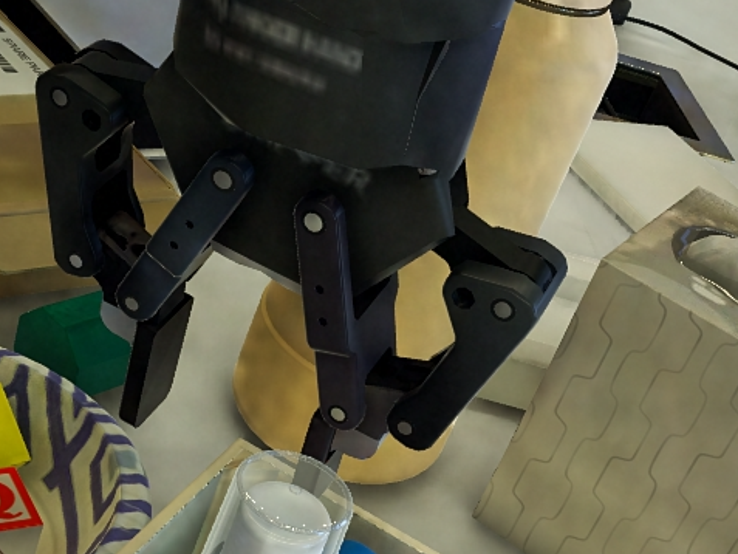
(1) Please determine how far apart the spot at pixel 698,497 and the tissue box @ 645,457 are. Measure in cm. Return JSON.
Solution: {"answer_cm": 2.4}
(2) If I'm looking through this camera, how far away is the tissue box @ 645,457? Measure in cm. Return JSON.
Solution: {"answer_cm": 53.0}
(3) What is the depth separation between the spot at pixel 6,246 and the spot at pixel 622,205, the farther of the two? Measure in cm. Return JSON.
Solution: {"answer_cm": 31.4}
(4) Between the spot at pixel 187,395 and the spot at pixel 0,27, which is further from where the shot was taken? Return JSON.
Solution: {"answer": "spot at pixel 0,27"}
